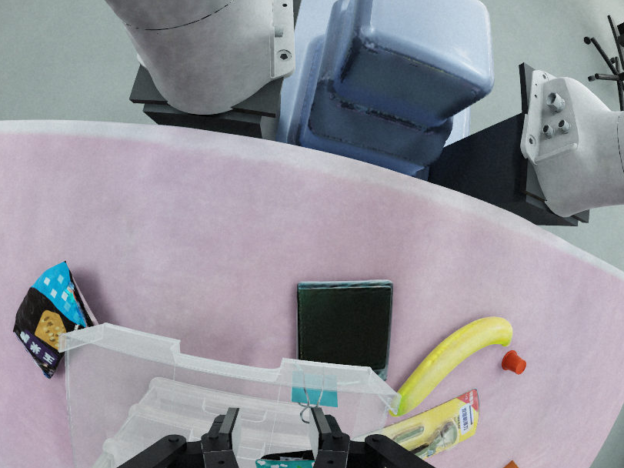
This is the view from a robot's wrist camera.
Question: how far is the yellow banana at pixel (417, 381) away from the gripper tips
Give it in centimeters.
Answer: 22.4

Question: Is the spot at pixel (63, 211) positioned to the left or right of the gripper in this frame?
Answer: left

Question: whats the distance gripper tips -> the spot at pixel (354, 305)
Give it in centimeters.
Answer: 17.5

Question: If the gripper moves 6 cm in the direction it points, is it still short of the spot at pixel (63, 211), or not? Return a boolean.
Answer: true

